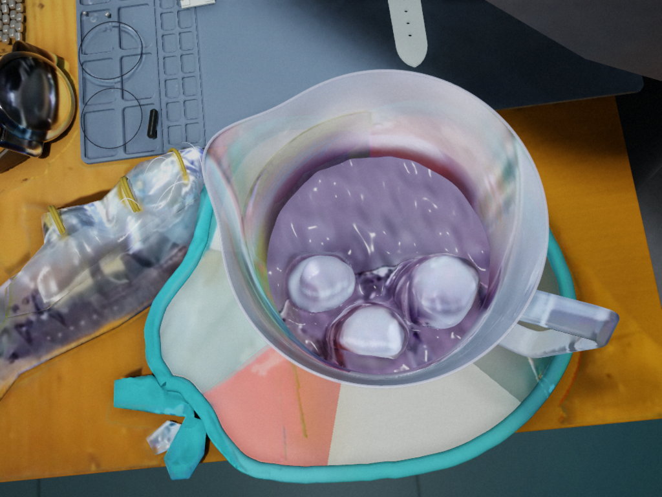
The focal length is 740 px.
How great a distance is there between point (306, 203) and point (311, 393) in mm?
83

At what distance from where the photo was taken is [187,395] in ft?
1.067

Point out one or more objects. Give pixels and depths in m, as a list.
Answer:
- translucent plastic jug (339, 194): 0.315 m
- white strap (407, 46): 0.371 m

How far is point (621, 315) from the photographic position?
33.8 centimetres

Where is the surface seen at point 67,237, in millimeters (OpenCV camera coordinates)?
(-123, -5, 344)

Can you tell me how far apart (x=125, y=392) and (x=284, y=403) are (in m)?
0.072

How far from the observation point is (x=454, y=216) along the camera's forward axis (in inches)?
12.10

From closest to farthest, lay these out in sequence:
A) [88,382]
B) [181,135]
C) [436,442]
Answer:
[436,442] → [88,382] → [181,135]

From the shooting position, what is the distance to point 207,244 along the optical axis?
347 millimetres

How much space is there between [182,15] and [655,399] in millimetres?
298

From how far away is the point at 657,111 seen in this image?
60.2 centimetres

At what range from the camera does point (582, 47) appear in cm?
9.9

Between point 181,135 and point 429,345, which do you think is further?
point 181,135

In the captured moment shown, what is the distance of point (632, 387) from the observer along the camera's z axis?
32.9cm

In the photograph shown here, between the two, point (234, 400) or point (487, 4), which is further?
point (487, 4)

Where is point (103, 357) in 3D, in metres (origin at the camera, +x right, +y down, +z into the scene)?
(-0.106, 0.051, 0.345)

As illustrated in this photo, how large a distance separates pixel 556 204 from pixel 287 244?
134mm

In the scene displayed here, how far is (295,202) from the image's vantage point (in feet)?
1.032
